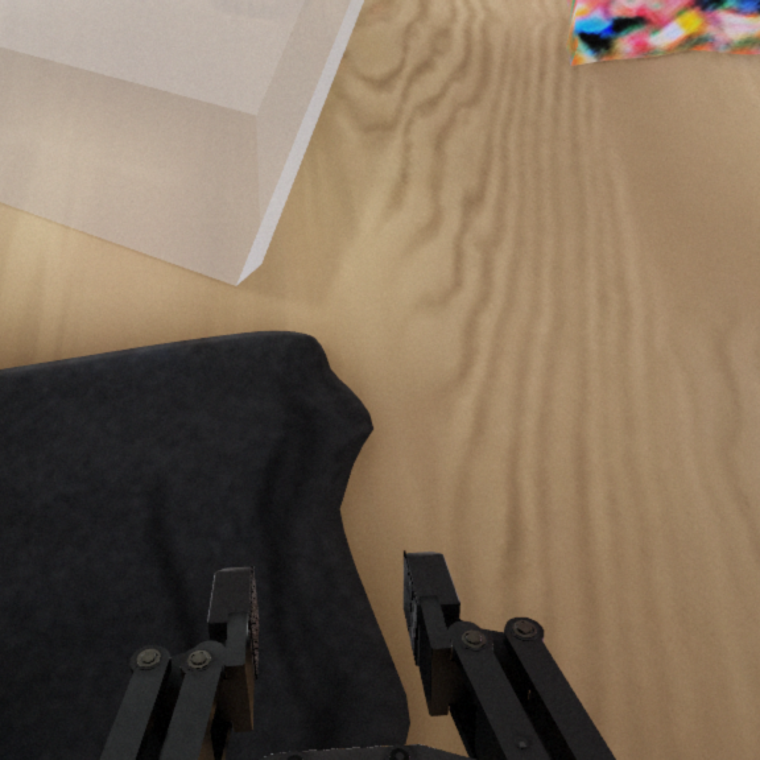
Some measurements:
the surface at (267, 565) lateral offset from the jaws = left by 0.015m
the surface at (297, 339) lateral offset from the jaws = left by 0.005m
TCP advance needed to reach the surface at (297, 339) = 0.110m
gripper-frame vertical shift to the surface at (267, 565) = down by 0.030m
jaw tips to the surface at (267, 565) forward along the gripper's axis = 0.043m
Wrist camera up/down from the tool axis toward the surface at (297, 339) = up
